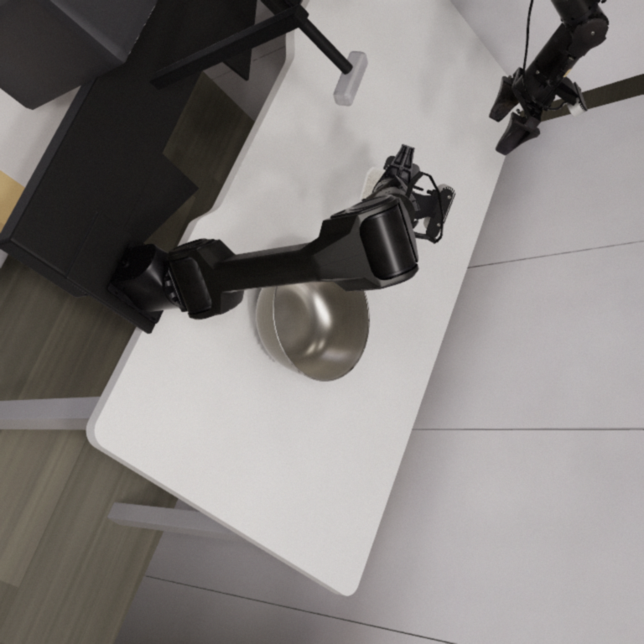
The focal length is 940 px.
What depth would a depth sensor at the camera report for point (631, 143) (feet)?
6.4 feet.
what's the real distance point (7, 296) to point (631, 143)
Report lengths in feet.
4.5 feet.
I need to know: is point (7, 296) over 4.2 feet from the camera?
Yes.
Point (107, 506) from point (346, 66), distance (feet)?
4.3 feet.
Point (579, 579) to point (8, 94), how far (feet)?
3.8 feet.
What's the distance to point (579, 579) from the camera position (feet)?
4.8 feet.
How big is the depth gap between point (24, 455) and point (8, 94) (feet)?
2.0 feet.
